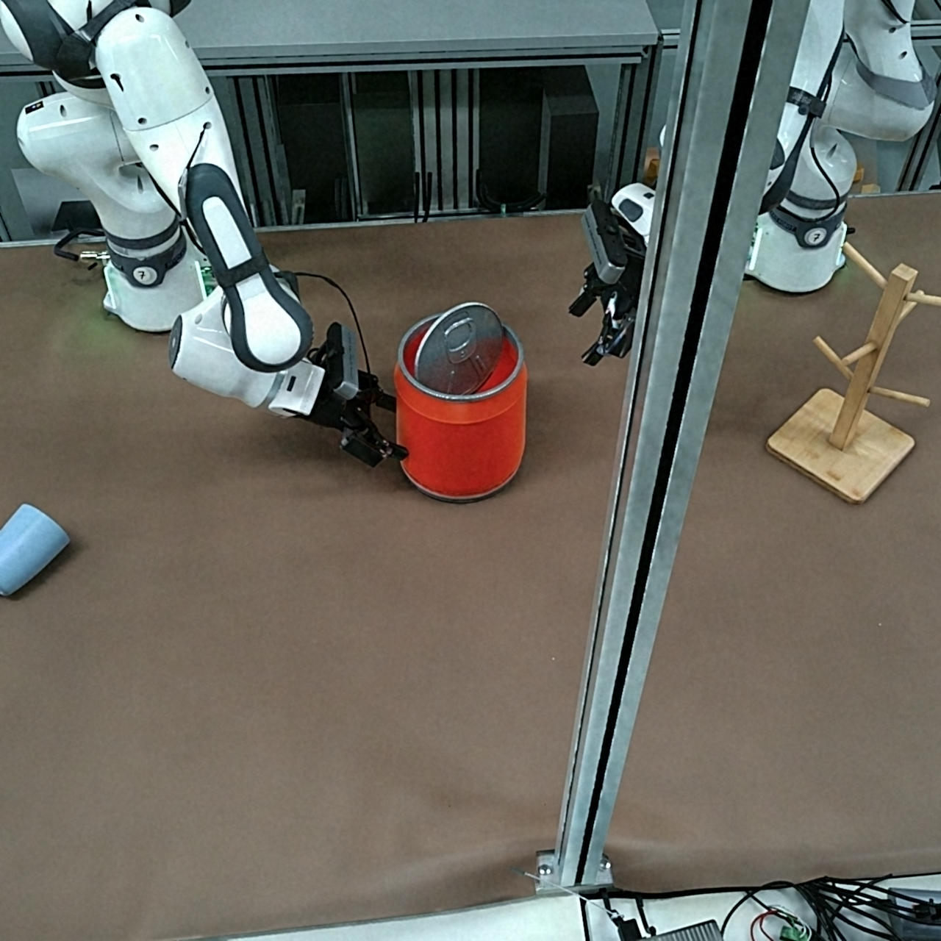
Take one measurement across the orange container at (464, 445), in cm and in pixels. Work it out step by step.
Actual size ≈ 16.8 cm
Endpoints: (405, 447), (524, 443)
Size in the image = √((524 - 405)² + (447 - 443)²) = 119 px
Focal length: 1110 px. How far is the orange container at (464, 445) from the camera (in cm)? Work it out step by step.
Depth = focal length × actual size / size in the image = 1110 × 16.8 / 119 = 156.7 cm
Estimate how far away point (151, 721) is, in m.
1.370
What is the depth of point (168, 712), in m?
1.377
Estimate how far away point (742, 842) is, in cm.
127.3
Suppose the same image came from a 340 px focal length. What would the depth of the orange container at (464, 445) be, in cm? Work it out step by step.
Depth = focal length × actual size / size in the image = 340 × 16.8 / 119 = 48.0 cm
